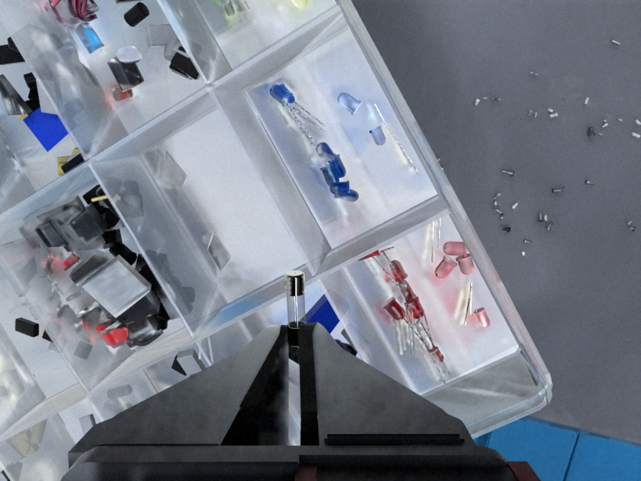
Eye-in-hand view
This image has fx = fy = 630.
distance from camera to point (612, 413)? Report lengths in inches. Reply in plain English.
The distance from the camera to point (612, 413) is 11.9 inches.
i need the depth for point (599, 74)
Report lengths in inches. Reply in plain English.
Point (599, 74) appears at a camera distance of 11.0 inches.
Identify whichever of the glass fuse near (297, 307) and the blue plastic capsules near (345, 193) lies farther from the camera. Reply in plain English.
Checking the glass fuse near (297, 307) against the blue plastic capsules near (345, 193), the farther from the camera turns out to be the blue plastic capsules.
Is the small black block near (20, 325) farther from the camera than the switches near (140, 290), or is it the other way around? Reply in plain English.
Looking at the small black block near (20, 325) and the switches near (140, 290), the one further back is the small black block.
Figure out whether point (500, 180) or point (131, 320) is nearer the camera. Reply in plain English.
Between point (131, 320) and point (500, 180), the lens is nearest to point (131, 320).
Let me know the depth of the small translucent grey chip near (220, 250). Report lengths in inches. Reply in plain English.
The depth at the small translucent grey chip near (220, 250) is 9.1 inches.
